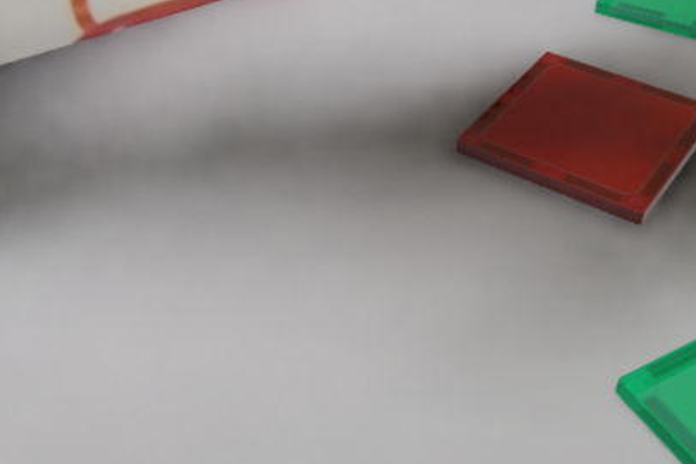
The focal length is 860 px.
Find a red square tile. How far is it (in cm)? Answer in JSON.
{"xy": [569, 133], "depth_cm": 32.7}
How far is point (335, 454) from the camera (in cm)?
23.9
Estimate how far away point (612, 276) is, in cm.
28.3
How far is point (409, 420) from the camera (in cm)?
24.6
